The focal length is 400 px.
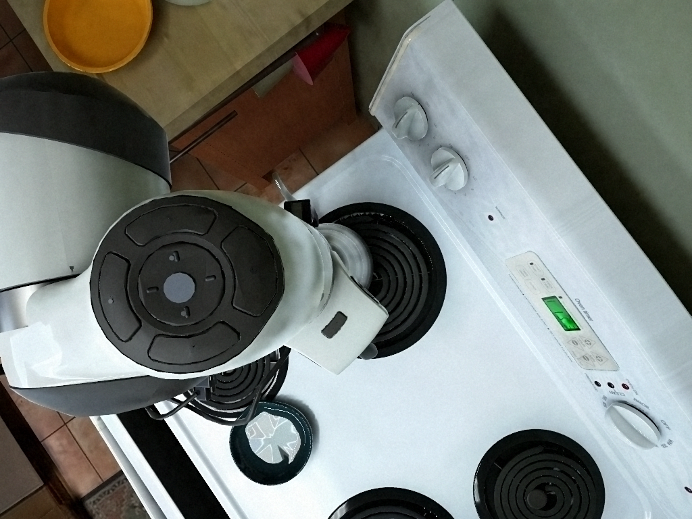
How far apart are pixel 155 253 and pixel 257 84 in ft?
2.551

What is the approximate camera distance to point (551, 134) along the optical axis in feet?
1.250

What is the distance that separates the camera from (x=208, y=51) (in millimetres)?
657

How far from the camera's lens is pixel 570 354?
18.20 inches

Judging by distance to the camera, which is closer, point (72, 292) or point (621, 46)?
point (72, 292)

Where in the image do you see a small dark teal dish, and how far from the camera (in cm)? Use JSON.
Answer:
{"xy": [263, 442], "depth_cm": 64.3}

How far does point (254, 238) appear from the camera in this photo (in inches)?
6.21

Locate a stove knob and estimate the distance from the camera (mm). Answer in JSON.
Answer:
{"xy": [635, 434], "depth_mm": 417}

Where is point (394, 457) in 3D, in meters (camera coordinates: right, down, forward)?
(0.076, 0.311, 0.632)

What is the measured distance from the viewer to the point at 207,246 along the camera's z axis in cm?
15.2

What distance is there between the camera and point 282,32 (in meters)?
0.648

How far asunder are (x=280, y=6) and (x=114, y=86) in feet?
0.999

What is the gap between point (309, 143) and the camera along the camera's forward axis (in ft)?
5.083

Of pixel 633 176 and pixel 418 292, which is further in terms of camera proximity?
pixel 418 292

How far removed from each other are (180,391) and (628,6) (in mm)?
443

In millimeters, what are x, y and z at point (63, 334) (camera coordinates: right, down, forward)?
(-122, 33, 174)

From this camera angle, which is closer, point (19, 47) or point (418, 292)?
point (418, 292)

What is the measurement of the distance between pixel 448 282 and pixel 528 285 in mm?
177

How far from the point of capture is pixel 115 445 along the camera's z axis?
2.565 ft
